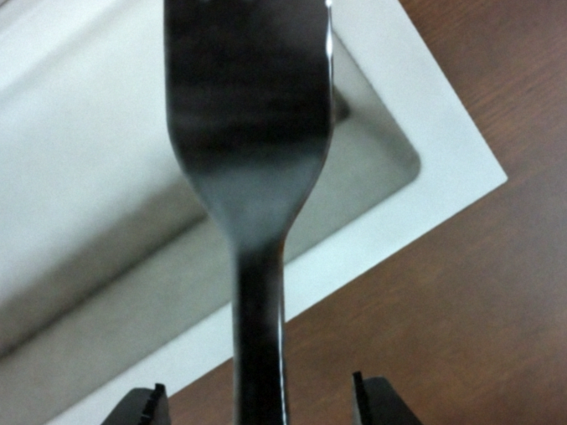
Of the surface at (255, 382) and the surface at (150, 278), the camera is farther from the surface at (150, 278).
The camera is separated from the silver fork at (244, 56) by 11 cm.
How much farther the surface at (433, 400) is than the surface at (382, 217) from the camera: 10 cm.
The camera is separated from the surface at (345, 264) by 21 cm.
The 3D distance between the silver fork at (244, 56) and the surface at (150, 278) comes to 15 cm.
Of the surface at (458, 122) and the surface at (139, 251), the more distant from the viewpoint is the surface at (139, 251).
